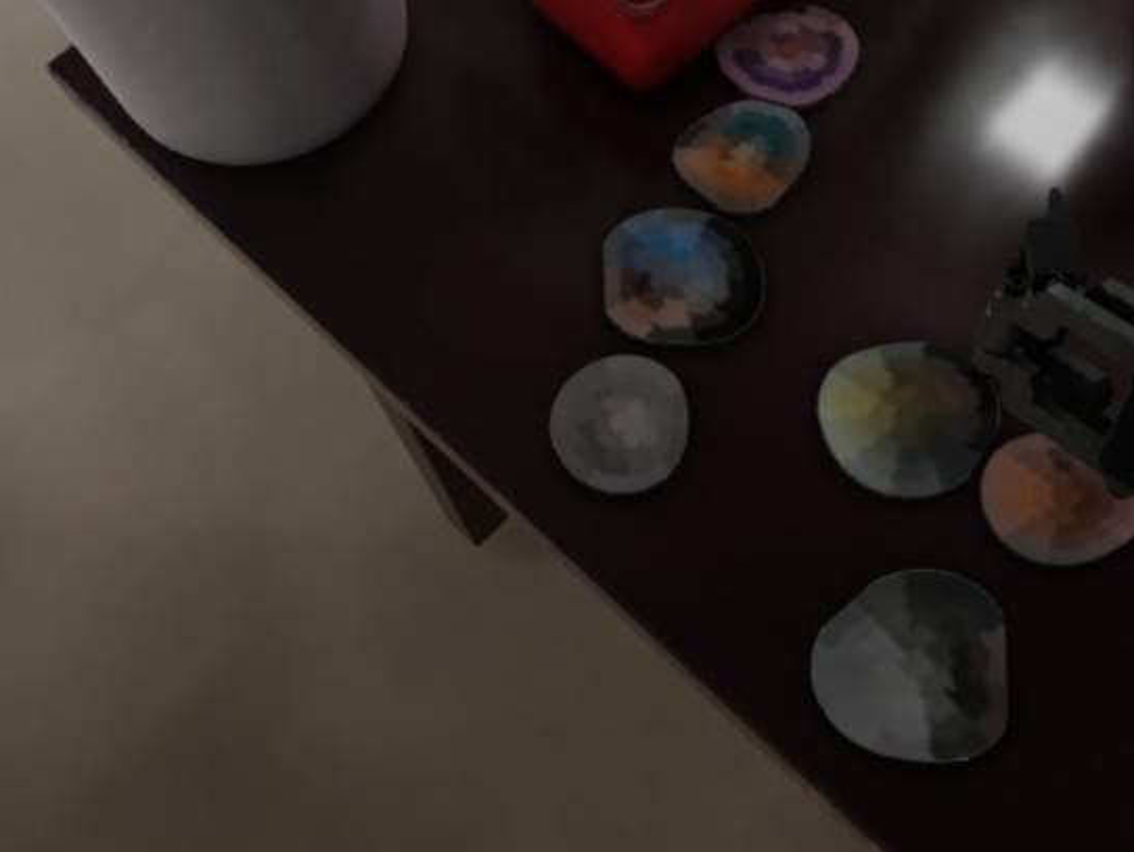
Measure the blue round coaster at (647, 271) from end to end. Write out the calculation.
Physical size ≈ 7.1 cm
Endpoints: (604, 277), (763, 277)
Apparent size = 763 - 604 = 159 px
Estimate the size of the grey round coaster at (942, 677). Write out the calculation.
Physical size ≈ 7.7 cm
Endpoints: (809, 670), (1006, 663)
Apparent size = sqrt((1006 - 809)^2 + (670 - 663)^2) = 197 px
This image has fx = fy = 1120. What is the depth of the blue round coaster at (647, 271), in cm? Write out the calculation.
Distance from the camera = focal length * physical size / apparent size = 1120 * 7.1 / 159 = 50.0 cm
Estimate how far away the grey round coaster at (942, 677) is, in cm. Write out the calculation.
Distance from the camera = focal length * physical size / apparent size = 1120 * 7.7 / 197 = 43.8 cm
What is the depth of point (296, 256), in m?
0.527
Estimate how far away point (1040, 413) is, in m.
0.281
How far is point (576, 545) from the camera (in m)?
0.475
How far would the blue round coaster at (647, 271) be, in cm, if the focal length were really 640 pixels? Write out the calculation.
Distance from the camera = focal length * physical size / apparent size = 640 * 7.1 / 159 = 28.6 cm
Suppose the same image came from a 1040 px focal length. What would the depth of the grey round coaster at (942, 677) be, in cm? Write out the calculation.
Distance from the camera = focal length * physical size / apparent size = 1040 * 7.7 / 197 = 40.6 cm
